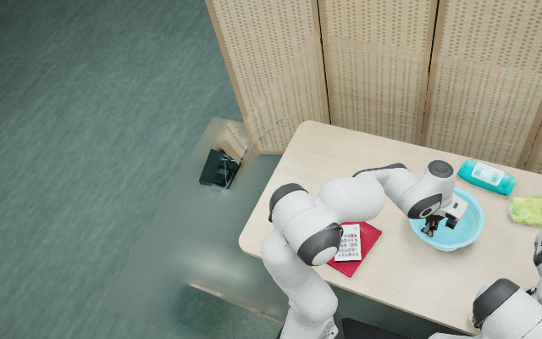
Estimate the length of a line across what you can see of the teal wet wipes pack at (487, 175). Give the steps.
Actual span ≈ 9.0 cm
Endpoints: (482, 188), (491, 166)
Apparent span = sqrt((491 - 482)^2 + (188 - 166)^2) = 24 px
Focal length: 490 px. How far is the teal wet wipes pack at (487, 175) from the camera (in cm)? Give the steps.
Distance = focal length * actual span / apparent span = 490 * 9.0 / 24 = 183.8 cm
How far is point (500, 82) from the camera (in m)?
2.025
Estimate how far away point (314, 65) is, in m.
2.379
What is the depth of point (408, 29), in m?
2.013
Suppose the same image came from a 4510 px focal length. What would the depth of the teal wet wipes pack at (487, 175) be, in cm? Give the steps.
Distance = focal length * actual span / apparent span = 4510 * 9.0 / 24 = 1691.2 cm
